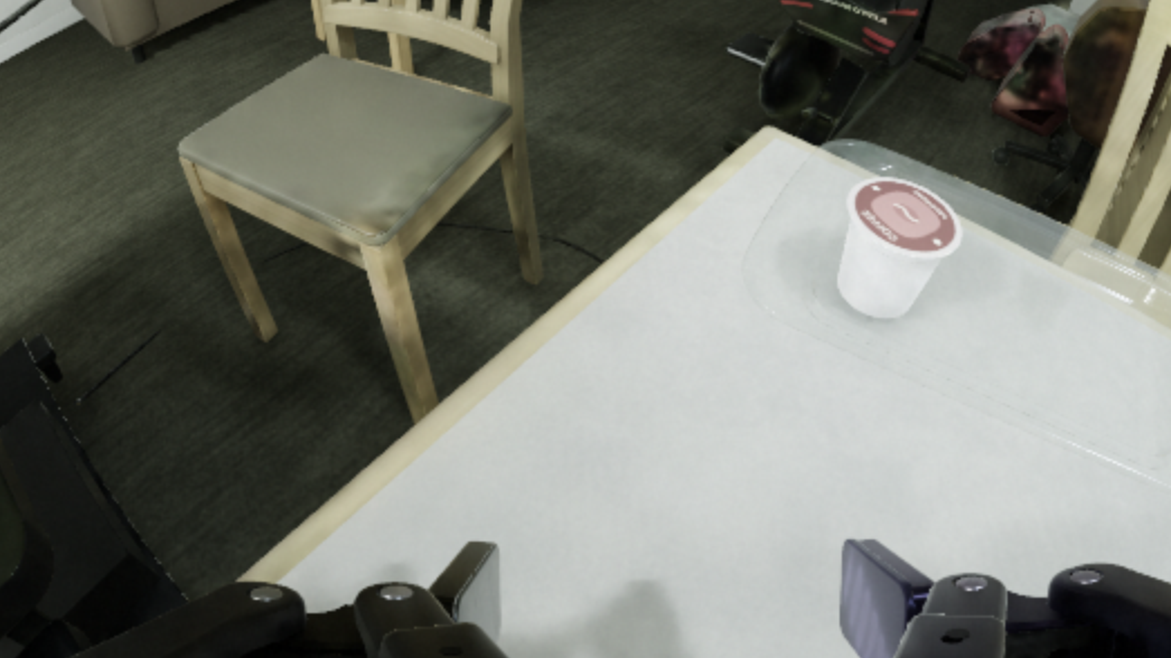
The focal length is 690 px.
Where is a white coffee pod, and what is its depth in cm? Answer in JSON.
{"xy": [916, 240], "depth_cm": 25.6}
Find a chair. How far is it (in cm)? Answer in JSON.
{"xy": [328, 142], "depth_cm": 88.2}
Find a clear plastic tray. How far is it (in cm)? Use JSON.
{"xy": [1131, 334], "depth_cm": 28.7}
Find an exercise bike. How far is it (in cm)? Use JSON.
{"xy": [834, 1], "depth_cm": 135.0}
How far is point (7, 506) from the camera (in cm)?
19.7
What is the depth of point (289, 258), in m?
1.32
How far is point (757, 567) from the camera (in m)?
0.21
